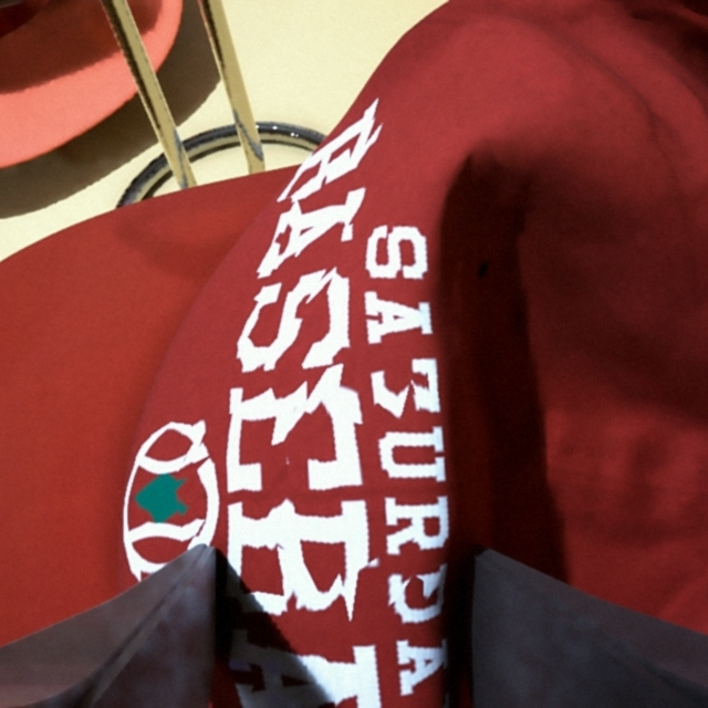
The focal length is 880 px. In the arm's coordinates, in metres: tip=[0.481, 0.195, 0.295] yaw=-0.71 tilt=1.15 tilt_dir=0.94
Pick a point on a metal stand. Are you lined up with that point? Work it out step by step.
Metal stand: at (121, 12)
Going straight down, the gripper lands at: (412, 703)
Gap right in the image ~ -0.074 m
Gap up in the image ~ 0.198 m
Image right, in the arm's axes = (cos(yaw), sin(yaw)) = (cos(-0.71), sin(-0.71)) = (0.758, -0.652)
Image up, in the arm's axes = (-sin(yaw), cos(yaw)) = (0.652, 0.758)
Move = gap right * image right + gap up * image up = -0.074 * (0.758, -0.652) + 0.198 * (0.652, 0.758) = (0.073, 0.198) m
Target = tip + move = (0.481, 0.195) + (0.073, 0.198) = (0.554, 0.393) m
Length of the move = sqrt(0.073**2 + 0.198**2) = 0.211 m
Lined up (within 0.02 m)? 0.211 >= 0.02, so no
